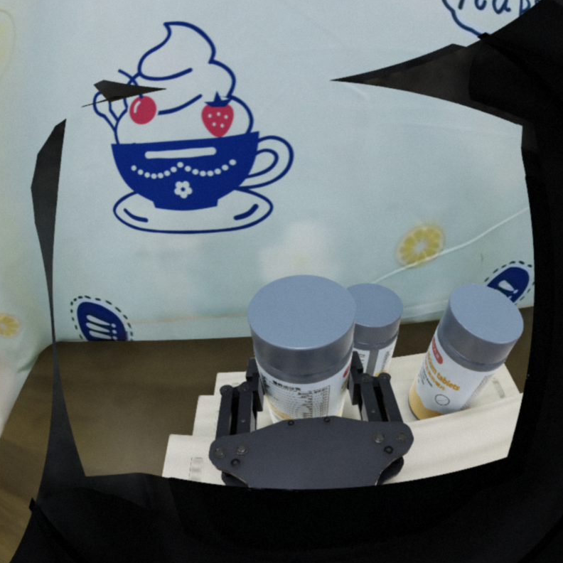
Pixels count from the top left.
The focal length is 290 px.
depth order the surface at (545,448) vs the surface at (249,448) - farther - The surface at (249,448).
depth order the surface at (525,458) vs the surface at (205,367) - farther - The surface at (205,367).
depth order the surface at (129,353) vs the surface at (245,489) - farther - The surface at (129,353).
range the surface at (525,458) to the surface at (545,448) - 1 cm.
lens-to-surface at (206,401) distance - 23 cm.
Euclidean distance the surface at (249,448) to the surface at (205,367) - 27 cm.
